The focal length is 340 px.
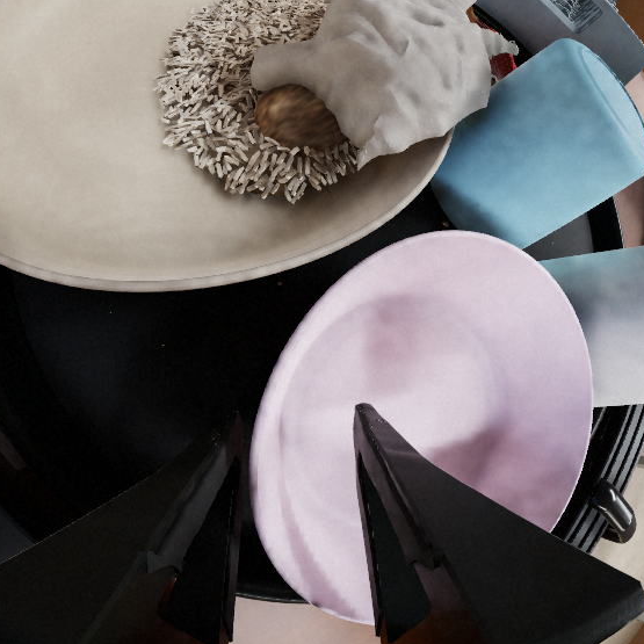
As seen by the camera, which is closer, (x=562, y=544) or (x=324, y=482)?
(x=562, y=544)

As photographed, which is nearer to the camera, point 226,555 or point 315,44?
point 226,555

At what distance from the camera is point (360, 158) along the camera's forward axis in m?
0.093

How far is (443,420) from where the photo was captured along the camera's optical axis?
5.10 inches

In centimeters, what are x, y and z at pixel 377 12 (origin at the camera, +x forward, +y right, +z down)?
(6.8, 1.8, -8.9)

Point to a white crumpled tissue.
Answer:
(383, 63)

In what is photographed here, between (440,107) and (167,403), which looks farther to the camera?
(167,403)

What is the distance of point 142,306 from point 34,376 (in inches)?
2.03

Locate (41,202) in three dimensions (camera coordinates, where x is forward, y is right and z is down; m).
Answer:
(0.081, -0.095, -0.038)

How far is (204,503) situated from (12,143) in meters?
0.138

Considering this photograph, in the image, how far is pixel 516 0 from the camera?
133 mm

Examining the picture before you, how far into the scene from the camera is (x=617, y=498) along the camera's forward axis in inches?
5.27

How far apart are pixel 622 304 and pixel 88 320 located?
18.5 centimetres

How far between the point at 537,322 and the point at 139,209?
0.146 m

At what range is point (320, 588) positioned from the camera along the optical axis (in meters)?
0.073

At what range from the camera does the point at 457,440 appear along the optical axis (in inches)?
5.14

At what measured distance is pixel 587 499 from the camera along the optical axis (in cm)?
14.3

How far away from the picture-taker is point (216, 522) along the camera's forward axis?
0.071 meters
